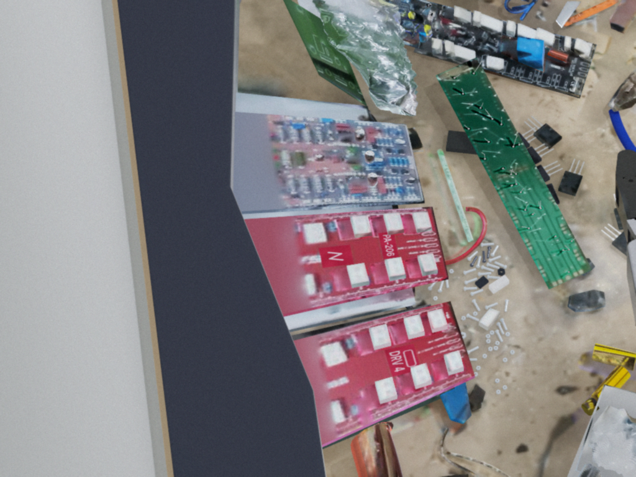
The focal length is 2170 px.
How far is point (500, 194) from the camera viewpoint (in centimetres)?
241.3

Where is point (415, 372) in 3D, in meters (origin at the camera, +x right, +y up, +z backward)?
(0.102, -0.140, -2.268)

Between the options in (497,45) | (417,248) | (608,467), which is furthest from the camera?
(497,45)

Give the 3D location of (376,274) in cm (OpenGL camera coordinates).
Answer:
(6.3, -3.9, -235.2)

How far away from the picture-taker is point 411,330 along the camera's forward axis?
2.29 m

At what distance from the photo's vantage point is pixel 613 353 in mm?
2306

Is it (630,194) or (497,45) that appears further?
(497,45)

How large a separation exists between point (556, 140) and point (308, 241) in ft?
1.02

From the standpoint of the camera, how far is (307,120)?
2454 millimetres

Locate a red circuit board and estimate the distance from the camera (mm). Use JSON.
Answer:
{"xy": [354, 370], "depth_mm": 2282}

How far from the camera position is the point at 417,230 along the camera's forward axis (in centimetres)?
237.1

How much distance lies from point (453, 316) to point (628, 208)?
224 millimetres

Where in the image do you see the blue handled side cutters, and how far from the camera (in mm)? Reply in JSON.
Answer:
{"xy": [625, 143], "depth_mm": 2446}

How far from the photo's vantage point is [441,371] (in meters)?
2.28

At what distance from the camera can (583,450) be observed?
2.27 meters

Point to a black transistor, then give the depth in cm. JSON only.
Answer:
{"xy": [545, 134], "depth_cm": 245.7}

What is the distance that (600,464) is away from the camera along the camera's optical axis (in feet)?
7.22

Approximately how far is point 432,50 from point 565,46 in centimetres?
15.3

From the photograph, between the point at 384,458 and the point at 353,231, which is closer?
the point at 384,458

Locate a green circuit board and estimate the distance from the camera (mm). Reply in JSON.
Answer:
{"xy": [556, 245], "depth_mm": 2379}

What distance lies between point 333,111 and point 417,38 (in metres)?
0.14
